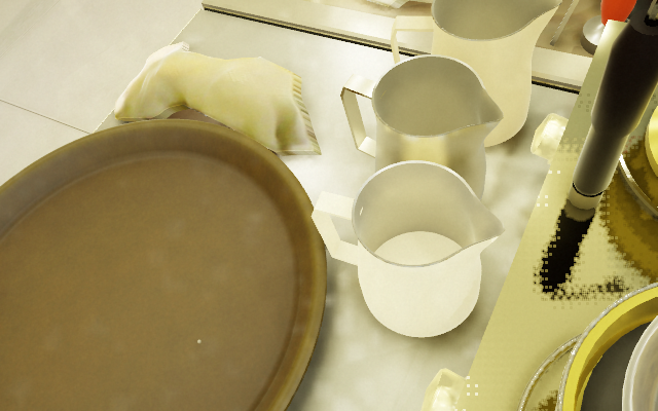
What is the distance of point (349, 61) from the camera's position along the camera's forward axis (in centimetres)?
54.5

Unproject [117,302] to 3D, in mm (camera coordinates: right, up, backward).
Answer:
(-169, -78, -438)

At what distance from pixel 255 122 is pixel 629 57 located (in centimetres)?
33.0

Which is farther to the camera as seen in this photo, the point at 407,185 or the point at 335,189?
the point at 335,189

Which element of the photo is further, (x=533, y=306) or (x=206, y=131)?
(x=206, y=131)

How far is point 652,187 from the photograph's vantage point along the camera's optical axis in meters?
0.32

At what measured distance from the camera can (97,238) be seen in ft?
1.56

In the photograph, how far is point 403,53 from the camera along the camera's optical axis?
1.770 feet

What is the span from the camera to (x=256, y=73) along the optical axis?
510mm

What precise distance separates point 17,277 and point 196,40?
304 mm

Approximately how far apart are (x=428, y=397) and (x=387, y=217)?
13.4cm

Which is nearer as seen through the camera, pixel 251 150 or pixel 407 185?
pixel 407 185

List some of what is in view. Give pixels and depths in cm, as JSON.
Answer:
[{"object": "milk pitcher", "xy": [434, 289], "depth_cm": 32.6}]

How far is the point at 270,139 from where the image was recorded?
487 mm

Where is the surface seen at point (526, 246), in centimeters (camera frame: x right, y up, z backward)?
(11.4, -2.3, -31.6)

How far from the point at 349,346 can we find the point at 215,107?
0.819 ft

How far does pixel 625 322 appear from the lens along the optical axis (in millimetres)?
223

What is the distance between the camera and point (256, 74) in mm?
509
